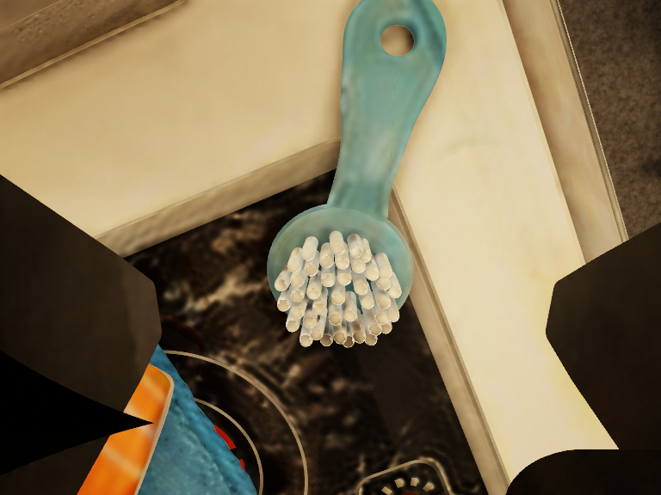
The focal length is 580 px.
How much is the distance from the spot at x=88, y=169 to the blue brush located at x=369, y=265, in inches? A rough figure will do.
around 4 inches

Any idea how far the spot at x=103, y=370 is from the spot at x=435, y=406, in inches? A rough figure will do.
around 5 inches

Which is further off, the spot at x=382, y=55 or the spot at x=651, y=102?
the spot at x=651, y=102

I'd like to know which is nearer the camera: the spot at x=435, y=406 or the blue brush located at x=369, y=265.
the blue brush located at x=369, y=265

i need the depth for the spot at x=119, y=367
Measure in inches. A rough figure will do.
around 3 inches

depth check: the spot at x=103, y=370 vs the spot at x=181, y=10, which is farther
the spot at x=181, y=10

